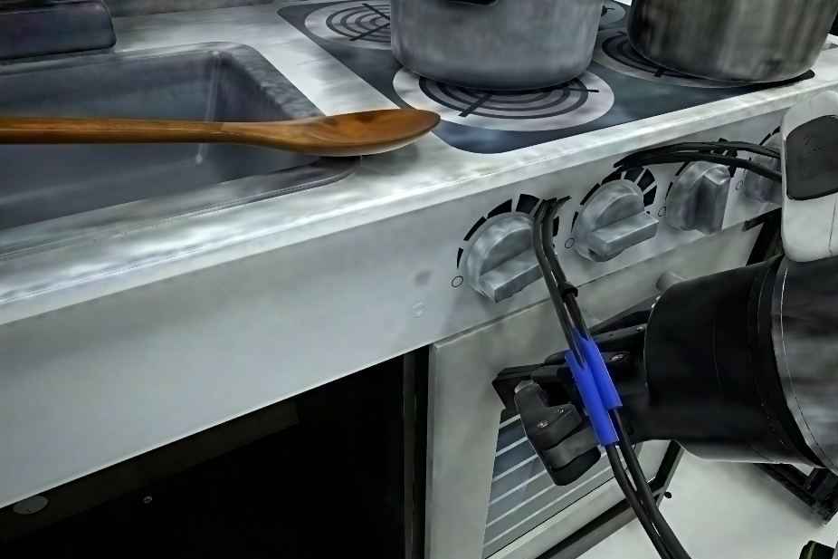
> I'm curious how wide the hob knob at x=615, y=212 is.
1) 173 mm 2) 44 mm 3) 69 mm 4) 109 mm
2
> quick check: the hob knob at x=615, y=212 or the wooden spoon closer to cam?
1) the wooden spoon 2) the hob knob
1
